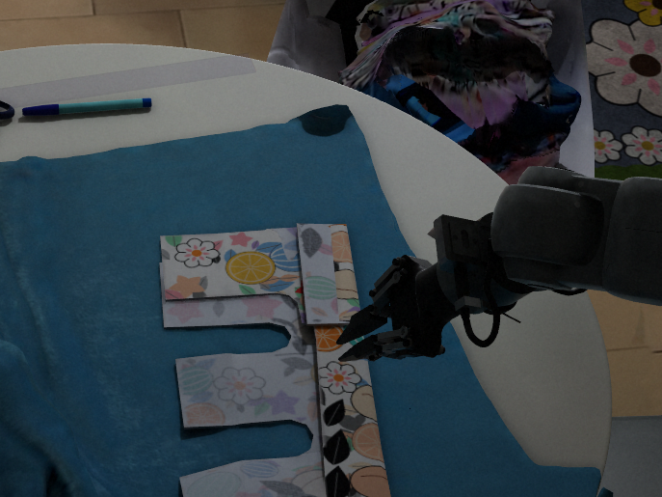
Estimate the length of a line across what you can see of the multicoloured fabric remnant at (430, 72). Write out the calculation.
Actual span ≈ 24.3 cm
Opposite edges: (365, 86), (546, 49)
Span in the image = sqrt((546 - 365)^2 + (86 - 49)^2) = 185 px
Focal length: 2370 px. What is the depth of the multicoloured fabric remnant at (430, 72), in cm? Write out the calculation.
Distance = focal length * actual span / span in the image = 2370 * 24.3 / 185 = 311.3 cm
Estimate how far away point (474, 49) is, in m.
2.985
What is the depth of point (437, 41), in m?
2.996
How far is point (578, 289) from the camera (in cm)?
201.1
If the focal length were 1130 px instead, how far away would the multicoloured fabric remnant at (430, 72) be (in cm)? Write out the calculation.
Distance = focal length * actual span / span in the image = 1130 * 24.3 / 185 = 148.4 cm
